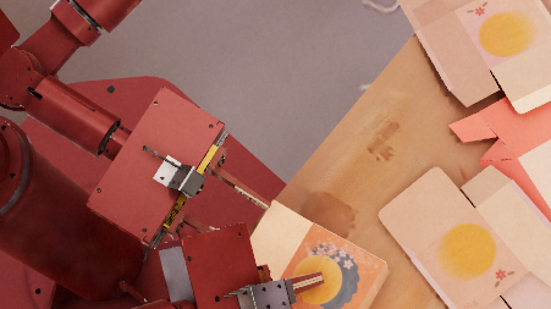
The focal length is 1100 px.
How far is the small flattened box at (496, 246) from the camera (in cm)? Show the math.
Physical span ~ 13.0 cm
Opposite edges: (437, 294), (540, 211)
Apparent span = sqrt((540 - 437)**2 + (294 - 211)**2) = 132 px
Depth = focal length * physical span / apparent span = 1100 * 13.0 / 132 = 108.3 cm
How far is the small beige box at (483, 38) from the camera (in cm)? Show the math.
Physical span ~ 13.0 cm
Opposite edges: (435, 67), (543, 4)
Apparent span = sqrt((543 - 435)**2 + (67 - 4)**2) = 125 px
Depth = focal length * physical span / apparent span = 1100 * 13.0 / 125 = 114.4 cm
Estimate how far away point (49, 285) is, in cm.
172.0
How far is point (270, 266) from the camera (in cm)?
108.9
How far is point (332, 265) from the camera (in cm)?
108.1
